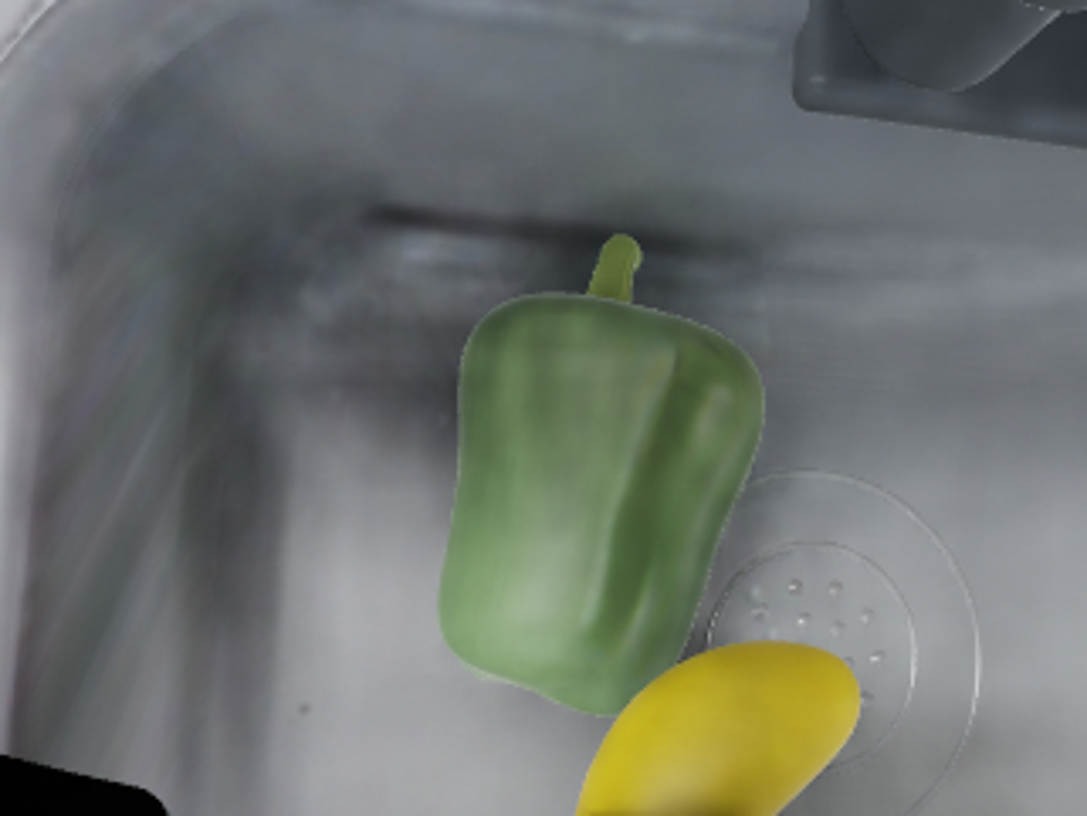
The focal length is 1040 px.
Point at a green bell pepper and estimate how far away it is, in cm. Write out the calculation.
Pixel: (560, 485)
Endpoints: (515, 687), (642, 304)
Apparent size = √((642 - 515)² + (687 - 304)²) = 404 px
Physical size ≈ 5.3 cm
Depth = focal length × physical size / apparent size = 1040 × 5.3 / 404 = 13.6 cm
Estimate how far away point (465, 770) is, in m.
0.17
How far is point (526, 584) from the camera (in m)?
0.13
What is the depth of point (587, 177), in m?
0.16
